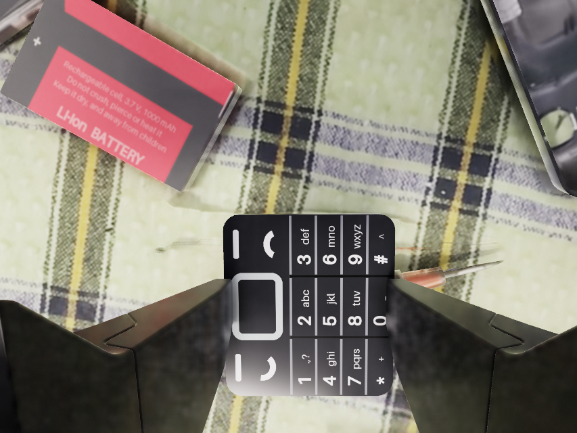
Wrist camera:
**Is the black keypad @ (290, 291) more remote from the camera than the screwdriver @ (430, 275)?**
no

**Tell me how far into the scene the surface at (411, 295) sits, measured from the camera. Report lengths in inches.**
Maybe 3.5 inches.

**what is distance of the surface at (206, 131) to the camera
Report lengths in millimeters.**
The depth is 155 millimeters.

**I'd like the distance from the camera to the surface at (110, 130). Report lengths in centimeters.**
Estimated at 15.6 centimeters.

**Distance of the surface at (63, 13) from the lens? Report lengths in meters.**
The camera is 0.149 meters from the surface at (63, 13).

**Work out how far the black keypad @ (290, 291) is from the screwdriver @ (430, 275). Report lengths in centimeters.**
Around 7.0 centimeters.

